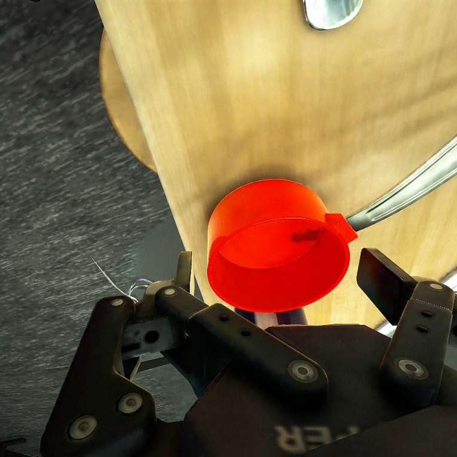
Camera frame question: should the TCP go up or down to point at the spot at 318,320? down
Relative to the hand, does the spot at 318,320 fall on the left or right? right
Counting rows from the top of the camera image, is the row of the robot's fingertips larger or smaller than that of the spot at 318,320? smaller
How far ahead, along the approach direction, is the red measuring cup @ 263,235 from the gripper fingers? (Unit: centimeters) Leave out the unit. 1.4
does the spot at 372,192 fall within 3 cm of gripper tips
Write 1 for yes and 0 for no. 0
